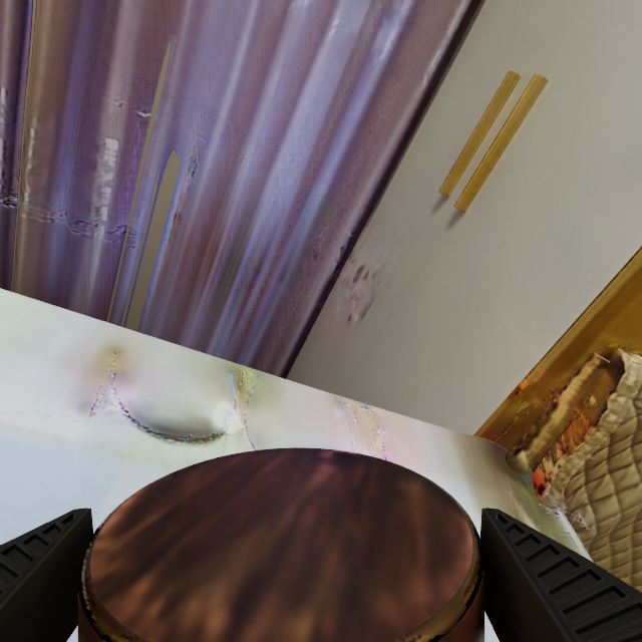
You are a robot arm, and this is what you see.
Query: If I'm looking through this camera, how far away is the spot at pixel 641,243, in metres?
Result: Approximately 0.404 m.
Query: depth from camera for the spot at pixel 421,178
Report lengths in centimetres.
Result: Approximately 91.7 cm.
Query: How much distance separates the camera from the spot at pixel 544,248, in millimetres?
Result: Approximately 520 mm.
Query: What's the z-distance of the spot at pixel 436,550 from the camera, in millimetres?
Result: Approximately 103 mm.
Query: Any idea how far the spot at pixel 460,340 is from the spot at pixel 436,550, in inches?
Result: Approximately 21.4 in.
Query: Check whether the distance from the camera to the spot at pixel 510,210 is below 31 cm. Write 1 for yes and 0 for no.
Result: 0
